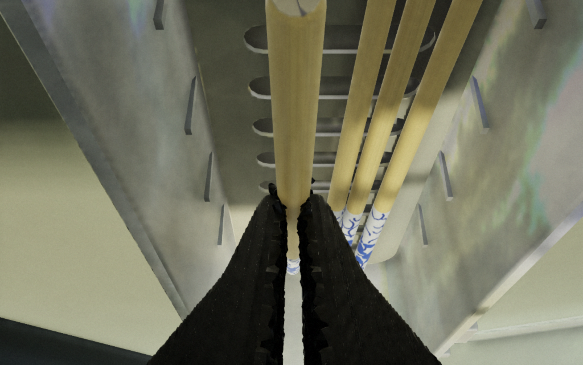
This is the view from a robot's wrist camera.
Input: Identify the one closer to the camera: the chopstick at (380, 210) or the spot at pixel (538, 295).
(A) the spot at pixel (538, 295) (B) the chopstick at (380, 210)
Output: B
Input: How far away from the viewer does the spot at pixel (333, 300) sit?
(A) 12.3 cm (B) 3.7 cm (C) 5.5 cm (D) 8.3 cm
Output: D
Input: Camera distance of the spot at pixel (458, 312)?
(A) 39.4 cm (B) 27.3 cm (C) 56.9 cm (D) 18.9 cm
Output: D
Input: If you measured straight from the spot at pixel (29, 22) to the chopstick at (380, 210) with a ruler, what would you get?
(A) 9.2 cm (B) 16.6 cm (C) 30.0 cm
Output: B
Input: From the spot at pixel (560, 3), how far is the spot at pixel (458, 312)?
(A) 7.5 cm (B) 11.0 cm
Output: B
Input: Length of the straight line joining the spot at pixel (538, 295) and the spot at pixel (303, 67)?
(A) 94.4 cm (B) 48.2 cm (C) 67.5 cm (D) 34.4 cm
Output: D
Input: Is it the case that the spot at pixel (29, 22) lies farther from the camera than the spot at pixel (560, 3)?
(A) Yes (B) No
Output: B
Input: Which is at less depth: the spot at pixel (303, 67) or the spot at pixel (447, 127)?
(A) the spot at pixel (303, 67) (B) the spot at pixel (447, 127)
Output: A
